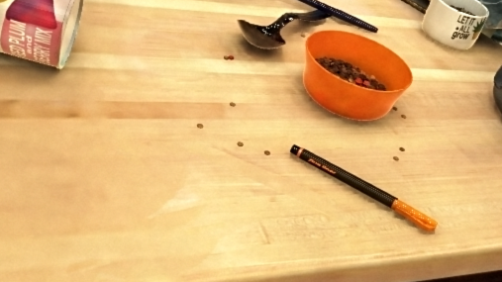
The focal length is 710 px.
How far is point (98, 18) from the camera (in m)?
0.752
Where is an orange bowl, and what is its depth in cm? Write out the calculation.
Position in the image: (348, 48)
Opposite edges: (305, 57), (400, 95)
Apparent size = sqrt((400 - 305)**2 + (95 - 57)**2) = 102 px
True size ~ 10.5 cm
Distance from the camera = focal length * true size / apparent size = 710 * 10.5 / 102 = 73.1 cm
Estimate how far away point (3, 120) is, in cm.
56.9
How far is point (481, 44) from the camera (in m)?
1.033
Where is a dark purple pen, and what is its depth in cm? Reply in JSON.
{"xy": [339, 13], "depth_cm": 93.4}
